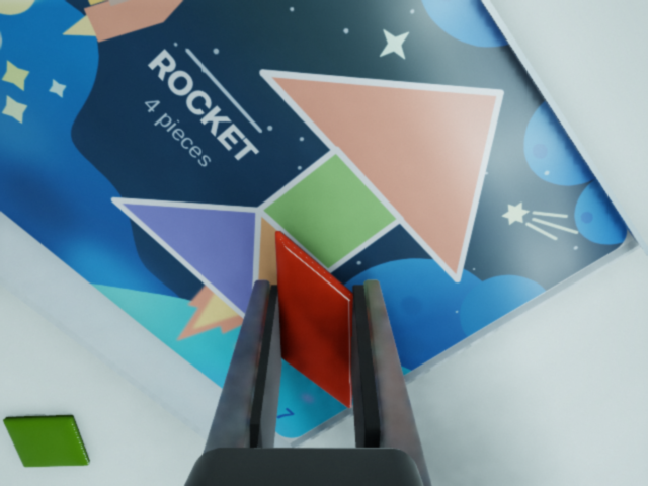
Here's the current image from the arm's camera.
I need to move sideways to line up with the green tangram square, and the move is 110 millimetres to the left.
To line the gripper up with the green tangram square in its own frame, it must move 89 millimetres down.
